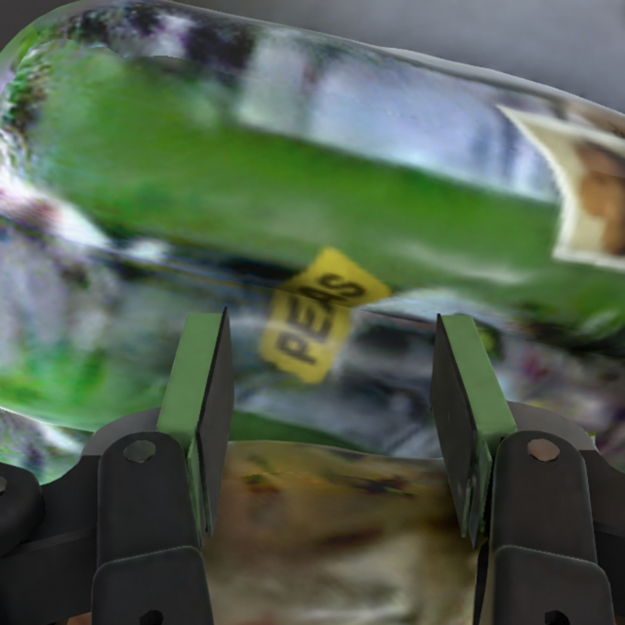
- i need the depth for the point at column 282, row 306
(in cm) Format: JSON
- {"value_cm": 14.3}
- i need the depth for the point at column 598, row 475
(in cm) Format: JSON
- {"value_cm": 9.5}
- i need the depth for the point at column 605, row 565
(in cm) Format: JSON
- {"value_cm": 9.0}
